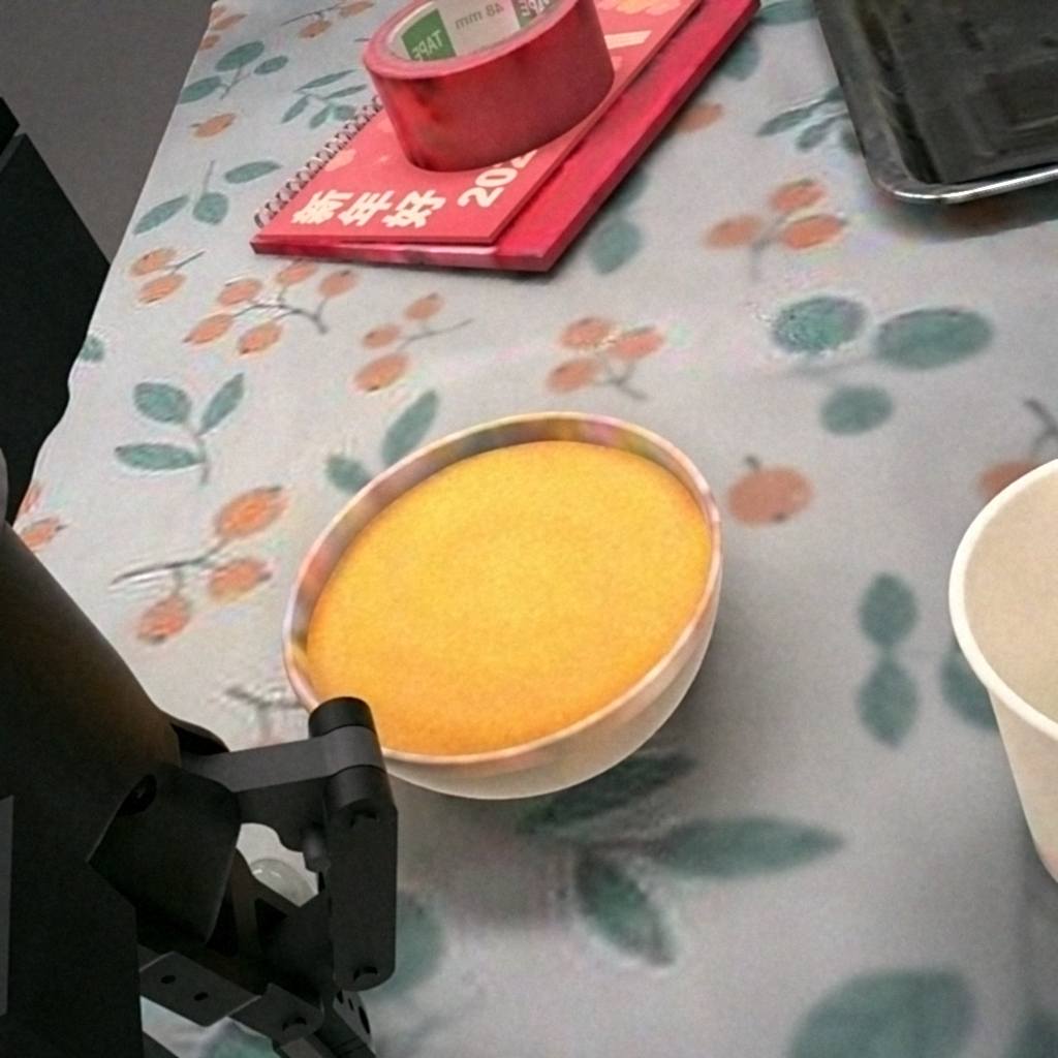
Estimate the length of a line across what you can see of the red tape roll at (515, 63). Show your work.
Physical size ≈ 10.3 cm
Edges: (382, 104), (605, 38)
Size in pixels = √((605 − 382)² + (104 − 38)²) = 233 px
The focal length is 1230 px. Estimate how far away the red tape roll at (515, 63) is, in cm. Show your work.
Depth = focal length × physical size ÷ size in pixels = 1230 × 10.3 ÷ 233 = 54.4 cm
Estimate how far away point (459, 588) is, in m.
0.32
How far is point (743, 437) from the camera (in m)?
0.40
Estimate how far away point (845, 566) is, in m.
0.35
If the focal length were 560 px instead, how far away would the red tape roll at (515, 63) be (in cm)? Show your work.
Depth = focal length × physical size ÷ size in pixels = 560 × 10.3 ÷ 233 = 24.8 cm
